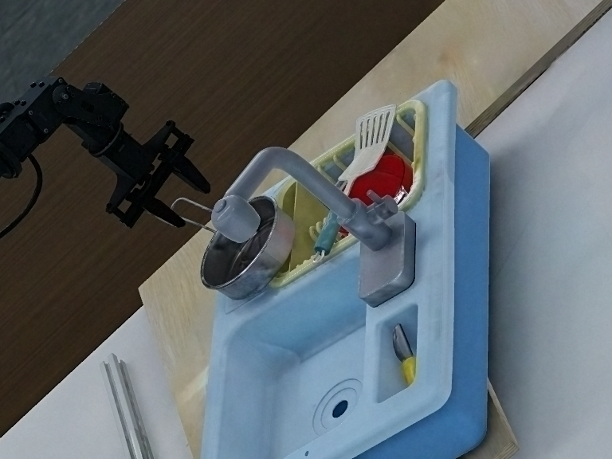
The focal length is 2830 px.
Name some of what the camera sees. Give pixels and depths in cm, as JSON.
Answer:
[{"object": "spatula", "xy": [373, 151], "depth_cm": 251.3}]

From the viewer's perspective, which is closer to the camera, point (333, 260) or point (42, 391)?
point (333, 260)

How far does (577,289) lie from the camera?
235.2cm

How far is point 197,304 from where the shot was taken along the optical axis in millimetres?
2770

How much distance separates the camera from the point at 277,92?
298.3 cm

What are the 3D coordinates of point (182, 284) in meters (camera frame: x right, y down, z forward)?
(-0.123, 0.054, 2.816)

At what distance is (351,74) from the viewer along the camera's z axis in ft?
9.485

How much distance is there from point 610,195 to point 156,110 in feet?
2.885

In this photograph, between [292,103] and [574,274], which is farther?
[292,103]

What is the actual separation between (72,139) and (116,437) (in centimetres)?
61.3

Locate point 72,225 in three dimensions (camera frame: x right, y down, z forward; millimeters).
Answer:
(-258, -4, 3138)

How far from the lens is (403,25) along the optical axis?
287.6cm

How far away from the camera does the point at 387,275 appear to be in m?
2.349

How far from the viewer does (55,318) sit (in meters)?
3.035

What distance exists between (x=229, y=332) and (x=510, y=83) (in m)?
0.353

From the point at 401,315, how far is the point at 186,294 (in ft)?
1.632

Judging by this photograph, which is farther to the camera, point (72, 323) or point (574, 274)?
point (72, 323)

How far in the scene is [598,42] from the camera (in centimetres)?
255.8
